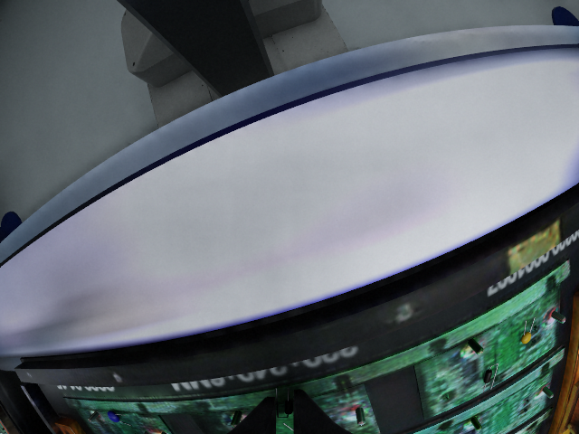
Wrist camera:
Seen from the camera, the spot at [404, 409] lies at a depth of 3.1 inches.
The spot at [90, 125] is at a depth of 35.2 inches.
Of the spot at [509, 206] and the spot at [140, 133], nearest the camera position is the spot at [509, 206].
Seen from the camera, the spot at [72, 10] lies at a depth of 33.8 inches.
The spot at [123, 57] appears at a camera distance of 33.8 inches.
